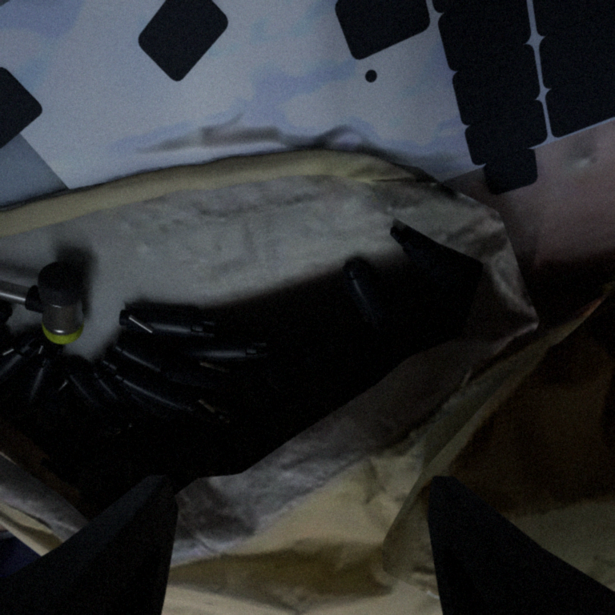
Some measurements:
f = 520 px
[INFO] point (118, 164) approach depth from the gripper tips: 18.9 cm.
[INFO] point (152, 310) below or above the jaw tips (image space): Above.
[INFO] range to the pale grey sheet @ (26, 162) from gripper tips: 24.7 cm.
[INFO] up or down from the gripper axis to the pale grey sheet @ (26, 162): Up.
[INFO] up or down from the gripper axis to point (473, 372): Down.
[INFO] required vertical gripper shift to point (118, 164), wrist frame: 5.0 cm up.
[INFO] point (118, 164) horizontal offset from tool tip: 9.9 cm to the left.
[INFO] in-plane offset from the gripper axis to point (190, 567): 7.5 cm to the left and 20.1 cm down.
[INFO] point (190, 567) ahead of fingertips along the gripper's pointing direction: 15.4 cm.
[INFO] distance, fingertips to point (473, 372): 20.5 cm.
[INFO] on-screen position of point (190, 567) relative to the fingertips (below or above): Below.
